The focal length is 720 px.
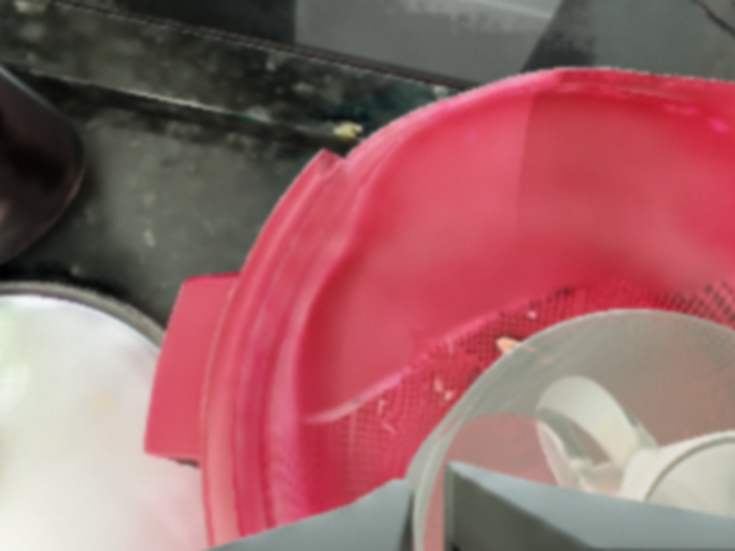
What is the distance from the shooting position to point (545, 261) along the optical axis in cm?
31.7

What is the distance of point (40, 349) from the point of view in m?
0.275

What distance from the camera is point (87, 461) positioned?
263mm

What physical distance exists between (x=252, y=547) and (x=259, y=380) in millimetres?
159

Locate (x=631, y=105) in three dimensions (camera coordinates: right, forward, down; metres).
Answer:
(0.100, 0.267, -0.065)

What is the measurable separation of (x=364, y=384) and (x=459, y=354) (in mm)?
42

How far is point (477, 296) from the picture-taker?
1.016ft

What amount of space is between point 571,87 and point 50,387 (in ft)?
0.713

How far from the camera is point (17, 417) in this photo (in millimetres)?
263

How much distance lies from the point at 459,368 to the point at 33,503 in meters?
0.163

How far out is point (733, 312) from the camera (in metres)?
0.309

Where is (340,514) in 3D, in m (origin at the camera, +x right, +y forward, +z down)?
(-0.003, 0.076, 0.024)

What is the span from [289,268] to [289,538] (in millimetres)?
157

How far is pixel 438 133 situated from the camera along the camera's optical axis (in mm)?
262

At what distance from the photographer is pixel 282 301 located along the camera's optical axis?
222mm

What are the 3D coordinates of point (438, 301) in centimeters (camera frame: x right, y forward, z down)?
(3.1, 30.8, 1.0)

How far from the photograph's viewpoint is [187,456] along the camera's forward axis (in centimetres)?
19.6
